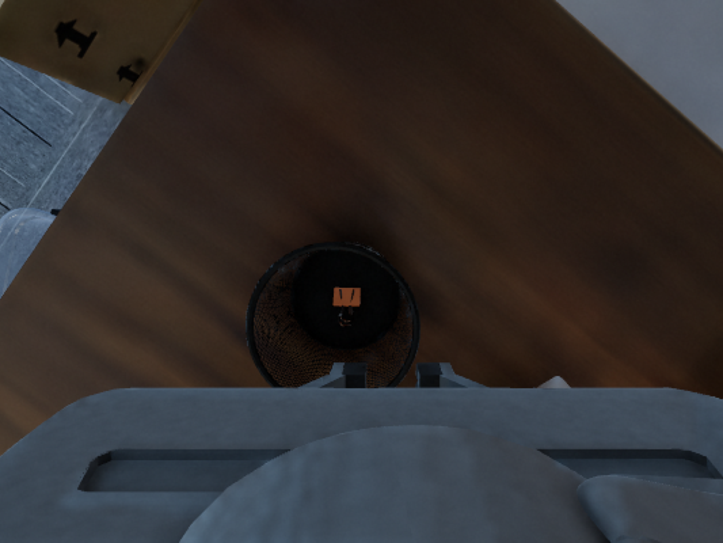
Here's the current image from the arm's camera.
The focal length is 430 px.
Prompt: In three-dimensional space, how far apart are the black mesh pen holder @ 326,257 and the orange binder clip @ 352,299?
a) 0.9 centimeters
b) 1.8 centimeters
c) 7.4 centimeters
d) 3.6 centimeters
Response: d

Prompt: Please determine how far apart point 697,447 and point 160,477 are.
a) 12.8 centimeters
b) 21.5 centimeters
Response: a

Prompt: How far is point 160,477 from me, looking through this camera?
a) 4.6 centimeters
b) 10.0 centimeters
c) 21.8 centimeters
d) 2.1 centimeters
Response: b

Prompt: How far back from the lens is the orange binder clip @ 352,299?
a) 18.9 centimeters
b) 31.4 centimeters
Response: b

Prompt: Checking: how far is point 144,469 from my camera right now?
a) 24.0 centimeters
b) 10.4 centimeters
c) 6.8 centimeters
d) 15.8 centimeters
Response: b

